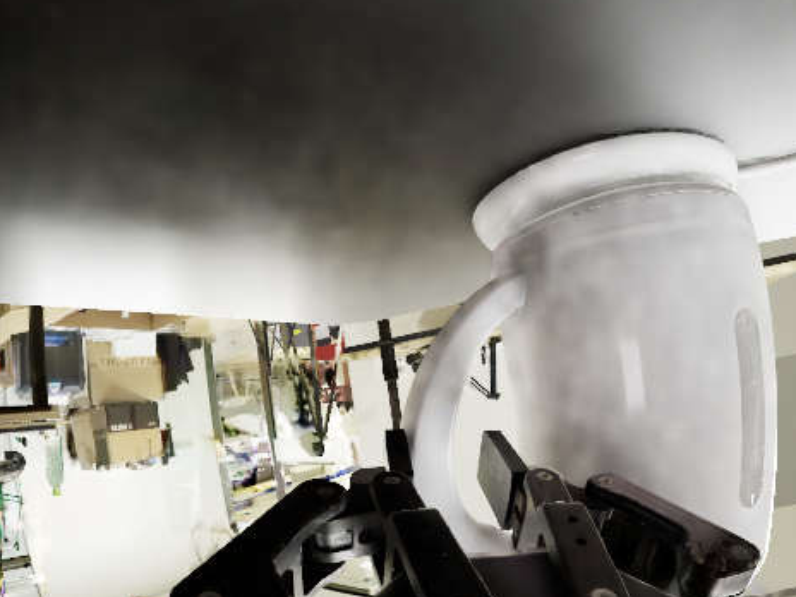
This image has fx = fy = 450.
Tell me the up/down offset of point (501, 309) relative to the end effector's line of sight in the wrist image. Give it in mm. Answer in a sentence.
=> Point (501, 309) is 55 millimetres up.
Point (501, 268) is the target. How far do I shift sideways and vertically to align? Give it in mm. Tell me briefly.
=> 28 millimetres right and 69 millimetres up, roughly.
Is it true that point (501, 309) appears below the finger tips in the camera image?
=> No.
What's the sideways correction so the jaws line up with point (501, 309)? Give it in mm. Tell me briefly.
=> Just about 22 millimetres right.
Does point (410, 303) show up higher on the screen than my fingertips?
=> Yes.
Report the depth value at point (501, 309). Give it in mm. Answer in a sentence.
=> The depth is 162 millimetres.
